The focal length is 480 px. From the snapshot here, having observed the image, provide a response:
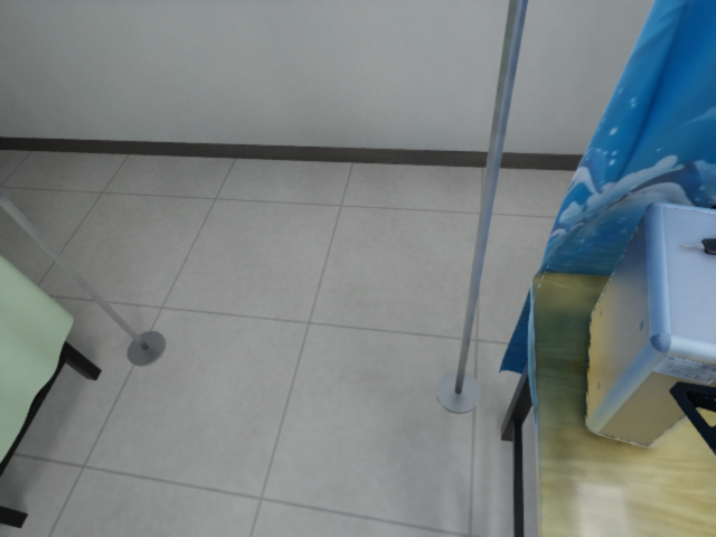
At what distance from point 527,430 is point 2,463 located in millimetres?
1527

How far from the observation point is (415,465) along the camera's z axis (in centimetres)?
140.8

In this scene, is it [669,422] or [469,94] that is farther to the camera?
[469,94]

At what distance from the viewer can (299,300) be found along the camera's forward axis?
181.3 centimetres

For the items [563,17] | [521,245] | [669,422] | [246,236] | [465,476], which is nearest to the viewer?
[669,422]

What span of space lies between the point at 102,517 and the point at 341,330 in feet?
3.022

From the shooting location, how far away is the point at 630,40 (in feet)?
5.318

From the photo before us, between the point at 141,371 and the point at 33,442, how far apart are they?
389 mm

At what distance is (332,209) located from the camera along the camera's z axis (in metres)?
2.087

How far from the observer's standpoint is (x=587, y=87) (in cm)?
177.9

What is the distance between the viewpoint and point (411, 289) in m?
1.790

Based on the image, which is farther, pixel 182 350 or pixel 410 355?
pixel 182 350

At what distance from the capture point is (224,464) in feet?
4.821

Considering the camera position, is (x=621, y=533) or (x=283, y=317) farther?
(x=283, y=317)

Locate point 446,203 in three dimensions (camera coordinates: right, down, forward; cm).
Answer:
(38.1, -28.1, 203.9)

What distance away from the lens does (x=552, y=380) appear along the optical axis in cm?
76.2

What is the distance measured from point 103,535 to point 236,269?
98.4cm

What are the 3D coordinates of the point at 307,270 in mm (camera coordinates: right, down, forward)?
(-203, 7, 1898)

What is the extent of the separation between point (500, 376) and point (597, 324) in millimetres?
847

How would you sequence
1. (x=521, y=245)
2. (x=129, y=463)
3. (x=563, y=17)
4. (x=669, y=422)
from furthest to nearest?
(x=521, y=245)
(x=563, y=17)
(x=129, y=463)
(x=669, y=422)

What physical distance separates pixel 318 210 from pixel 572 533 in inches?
64.75

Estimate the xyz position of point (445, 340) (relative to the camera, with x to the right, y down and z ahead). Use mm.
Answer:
(304, 250, 1646)

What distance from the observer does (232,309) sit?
5.975ft
